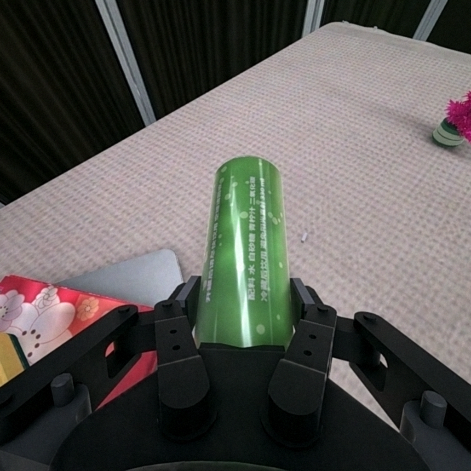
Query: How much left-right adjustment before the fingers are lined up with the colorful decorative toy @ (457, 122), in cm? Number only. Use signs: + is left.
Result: -27.7
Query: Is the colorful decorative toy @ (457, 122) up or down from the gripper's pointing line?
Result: up
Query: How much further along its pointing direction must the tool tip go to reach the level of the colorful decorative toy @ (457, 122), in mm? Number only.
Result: 206
